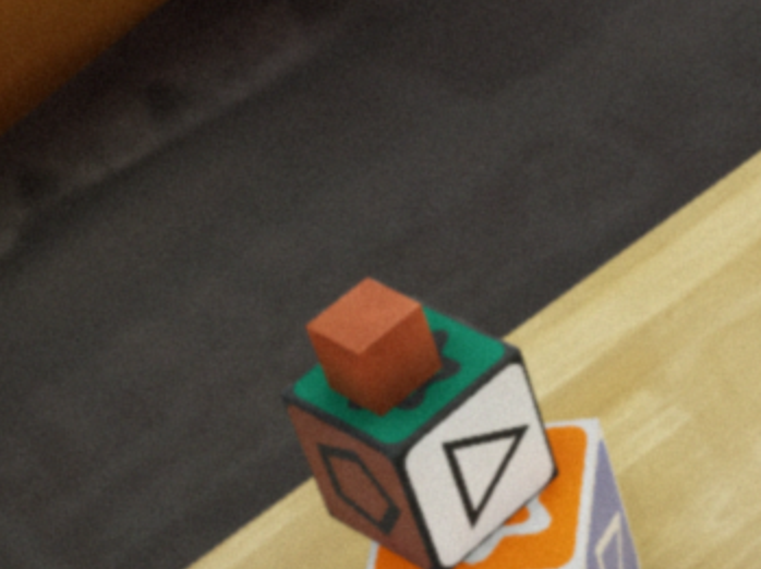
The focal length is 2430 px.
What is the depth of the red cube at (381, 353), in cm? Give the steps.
Physical size ≈ 3.5 cm
Edges: (338, 298), (411, 392)
Size in the image = sqrt((411 - 338)^2 + (392 - 298)^2) = 119 px
Depth = focal length * physical size / size in the image = 2430 * 3.5 / 119 = 71.5 cm
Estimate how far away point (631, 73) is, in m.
2.348
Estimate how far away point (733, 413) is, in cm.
86.3
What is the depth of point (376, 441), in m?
0.704
